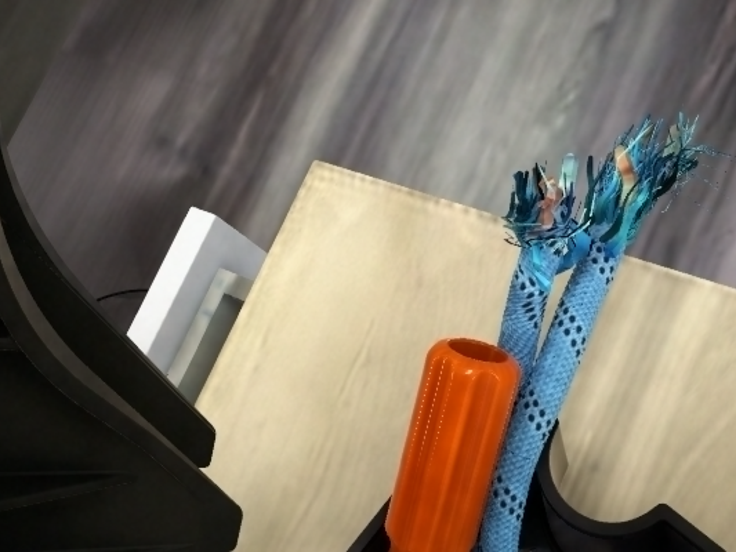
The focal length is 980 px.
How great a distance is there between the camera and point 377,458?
389 millimetres

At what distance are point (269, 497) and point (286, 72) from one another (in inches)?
49.83

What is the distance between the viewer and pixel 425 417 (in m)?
0.289

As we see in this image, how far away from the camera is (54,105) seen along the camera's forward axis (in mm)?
1771

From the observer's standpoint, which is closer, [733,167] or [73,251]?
[733,167]

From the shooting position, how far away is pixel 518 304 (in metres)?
0.296

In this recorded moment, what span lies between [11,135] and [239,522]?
1687 millimetres

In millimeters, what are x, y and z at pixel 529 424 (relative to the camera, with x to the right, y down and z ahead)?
(49, 45, 295)

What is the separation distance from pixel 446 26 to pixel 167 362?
1.085 metres

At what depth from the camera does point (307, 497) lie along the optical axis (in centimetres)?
39.5

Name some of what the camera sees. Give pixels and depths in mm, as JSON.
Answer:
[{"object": "blue rope", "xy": [622, 199], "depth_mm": 309}, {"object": "orange screwdriver", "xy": [449, 424], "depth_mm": 282}]

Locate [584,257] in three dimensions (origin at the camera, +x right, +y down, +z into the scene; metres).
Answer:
(0.069, -0.006, 0.308)

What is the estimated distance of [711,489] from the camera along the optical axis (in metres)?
0.337

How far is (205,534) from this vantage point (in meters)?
0.243

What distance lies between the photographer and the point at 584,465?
35.6 centimetres

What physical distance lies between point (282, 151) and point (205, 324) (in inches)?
40.67

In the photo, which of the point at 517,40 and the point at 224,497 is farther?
the point at 517,40
